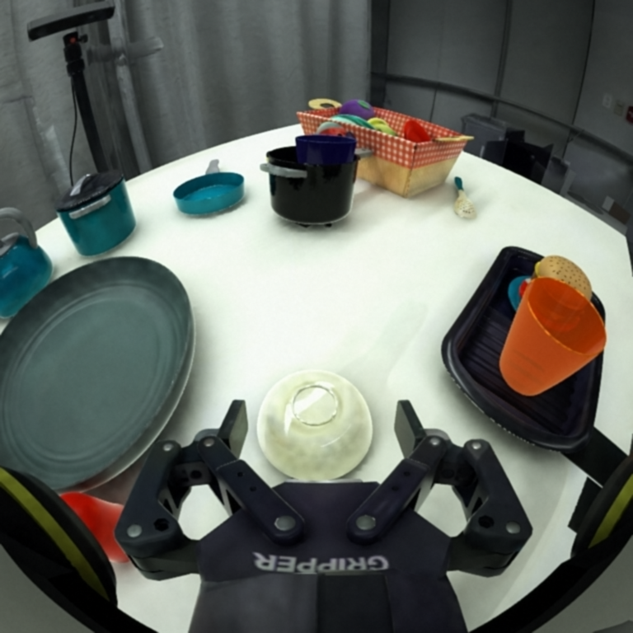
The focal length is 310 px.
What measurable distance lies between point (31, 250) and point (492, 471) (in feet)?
1.708

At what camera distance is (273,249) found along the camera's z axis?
354 millimetres

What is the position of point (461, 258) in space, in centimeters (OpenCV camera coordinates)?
(17.7, -7.1, 34.8)

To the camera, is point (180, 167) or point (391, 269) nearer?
point (391, 269)

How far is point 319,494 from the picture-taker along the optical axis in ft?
0.330

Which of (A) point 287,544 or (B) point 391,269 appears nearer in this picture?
(A) point 287,544

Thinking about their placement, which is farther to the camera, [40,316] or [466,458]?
[40,316]

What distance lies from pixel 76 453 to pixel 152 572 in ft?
0.551

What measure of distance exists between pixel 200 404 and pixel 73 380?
132 mm

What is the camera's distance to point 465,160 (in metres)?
0.624

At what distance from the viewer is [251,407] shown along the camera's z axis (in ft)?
0.728

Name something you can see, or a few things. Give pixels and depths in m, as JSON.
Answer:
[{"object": "black pot", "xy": [293, 199], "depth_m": 0.343}, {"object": "skimmer", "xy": [463, 199], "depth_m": 0.438}, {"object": "teal pan", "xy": [205, 188], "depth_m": 0.479}, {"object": "upturned white bowl", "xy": [293, 414], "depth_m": 0.181}, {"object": "orange cup", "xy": [555, 348], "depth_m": 0.163}]

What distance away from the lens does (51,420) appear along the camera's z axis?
0.190 meters

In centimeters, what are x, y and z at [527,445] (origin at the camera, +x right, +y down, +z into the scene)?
(16.7, 10.2, 19.2)

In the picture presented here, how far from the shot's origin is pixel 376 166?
447mm

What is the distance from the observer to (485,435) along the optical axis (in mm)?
201

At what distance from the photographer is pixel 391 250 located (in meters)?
0.355

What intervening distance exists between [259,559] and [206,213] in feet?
1.397
